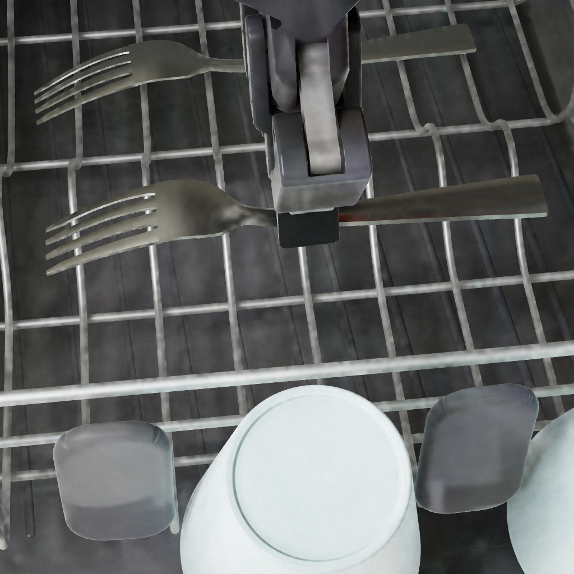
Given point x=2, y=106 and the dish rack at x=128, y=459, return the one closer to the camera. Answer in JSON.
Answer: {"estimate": "dish rack at x=128, y=459"}
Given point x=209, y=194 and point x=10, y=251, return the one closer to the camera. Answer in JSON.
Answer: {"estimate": "point x=209, y=194"}
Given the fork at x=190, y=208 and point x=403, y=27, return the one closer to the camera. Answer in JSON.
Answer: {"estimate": "fork at x=190, y=208"}
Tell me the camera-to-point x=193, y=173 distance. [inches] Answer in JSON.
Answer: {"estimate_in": 28.3}
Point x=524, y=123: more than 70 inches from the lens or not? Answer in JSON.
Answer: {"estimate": false}
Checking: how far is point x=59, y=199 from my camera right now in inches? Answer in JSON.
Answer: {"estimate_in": 27.8}
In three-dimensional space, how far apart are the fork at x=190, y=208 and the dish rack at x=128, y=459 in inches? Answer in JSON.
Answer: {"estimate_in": 3.8}
